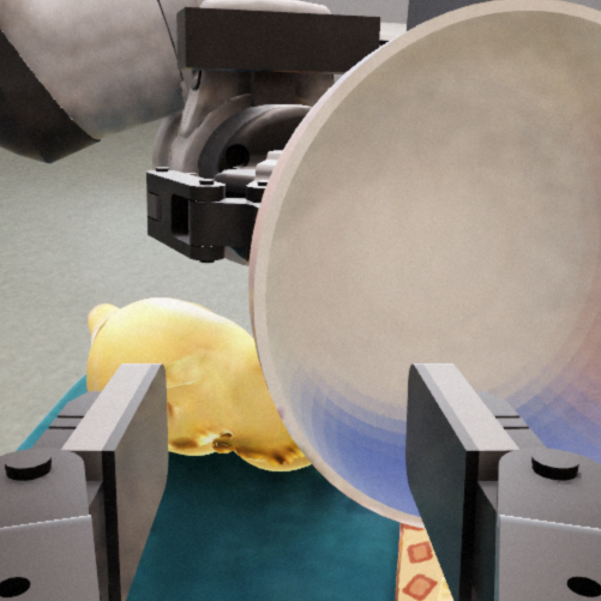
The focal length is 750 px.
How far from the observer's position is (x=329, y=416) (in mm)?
193

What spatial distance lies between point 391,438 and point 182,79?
272 millimetres

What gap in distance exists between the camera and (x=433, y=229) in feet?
0.684

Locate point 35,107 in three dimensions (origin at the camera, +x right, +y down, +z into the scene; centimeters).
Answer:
(-13.6, -9.9, 37.8)

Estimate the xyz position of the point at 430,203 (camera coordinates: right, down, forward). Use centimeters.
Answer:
(3.5, -2.7, 20.6)

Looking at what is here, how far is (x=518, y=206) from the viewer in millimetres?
214

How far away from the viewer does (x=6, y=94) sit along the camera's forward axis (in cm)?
37.0

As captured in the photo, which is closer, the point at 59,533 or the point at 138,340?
the point at 59,533

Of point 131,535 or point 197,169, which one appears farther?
point 197,169

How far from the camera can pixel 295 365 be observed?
0.190 meters

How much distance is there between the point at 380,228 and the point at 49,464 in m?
0.135

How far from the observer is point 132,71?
389 mm

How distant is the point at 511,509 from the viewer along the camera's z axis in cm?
7.8

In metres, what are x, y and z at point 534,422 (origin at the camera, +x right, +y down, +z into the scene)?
(0.065, 0.034, 0.213)

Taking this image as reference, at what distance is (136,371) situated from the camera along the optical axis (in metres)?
0.121

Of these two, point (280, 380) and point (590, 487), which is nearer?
point (590, 487)

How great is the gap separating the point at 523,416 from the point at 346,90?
0.112m

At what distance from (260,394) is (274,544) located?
0.311ft

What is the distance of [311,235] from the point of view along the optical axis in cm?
19.3

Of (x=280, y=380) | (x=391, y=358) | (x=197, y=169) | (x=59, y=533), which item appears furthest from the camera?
(x=197, y=169)

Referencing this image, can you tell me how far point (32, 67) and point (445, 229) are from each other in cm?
25.7

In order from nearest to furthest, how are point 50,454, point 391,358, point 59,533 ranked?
point 59,533 < point 50,454 < point 391,358

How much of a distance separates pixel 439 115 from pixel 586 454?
0.096m
